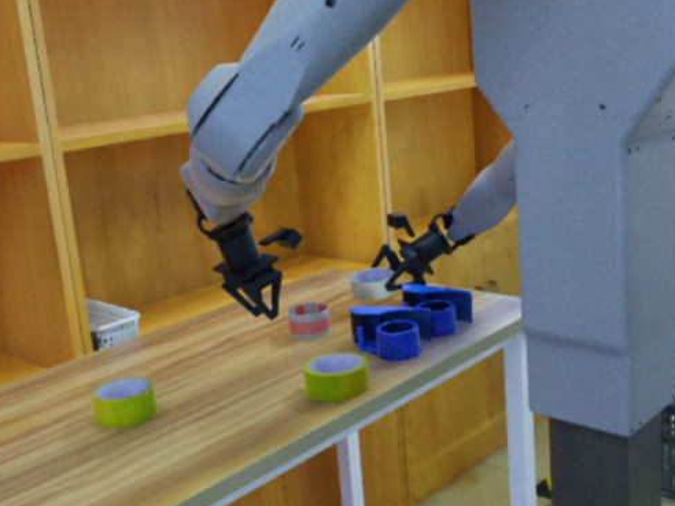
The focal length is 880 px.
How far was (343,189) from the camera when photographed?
7.598 ft

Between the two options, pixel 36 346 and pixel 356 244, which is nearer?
pixel 36 346

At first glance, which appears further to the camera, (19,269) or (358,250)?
(358,250)

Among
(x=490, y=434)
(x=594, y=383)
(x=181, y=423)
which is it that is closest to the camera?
(x=594, y=383)

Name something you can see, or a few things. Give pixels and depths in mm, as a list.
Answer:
- blue tape dispenser (402, 335): 1491 mm
- yellow tape roll (121, 394): 1415 mm
- white tape roll (368, 287): 1747 mm
- red striped tape roll (314, 317): 1640 mm

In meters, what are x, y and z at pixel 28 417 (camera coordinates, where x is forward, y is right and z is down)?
(1.410, -0.483, 0.257)

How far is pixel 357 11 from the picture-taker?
867mm

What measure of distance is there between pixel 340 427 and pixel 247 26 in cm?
127.8

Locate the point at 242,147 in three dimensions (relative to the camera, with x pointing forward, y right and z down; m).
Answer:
(0.902, -0.097, -0.107)

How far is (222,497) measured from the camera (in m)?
1.154

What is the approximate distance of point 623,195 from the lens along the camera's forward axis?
106.0 cm

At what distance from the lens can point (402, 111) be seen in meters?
2.718

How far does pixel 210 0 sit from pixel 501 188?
928 mm

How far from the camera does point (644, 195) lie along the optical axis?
43.19 inches

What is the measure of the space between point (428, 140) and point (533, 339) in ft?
5.535

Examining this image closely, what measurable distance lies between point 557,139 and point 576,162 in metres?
0.039

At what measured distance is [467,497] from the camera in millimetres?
2503

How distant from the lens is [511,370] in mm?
1755
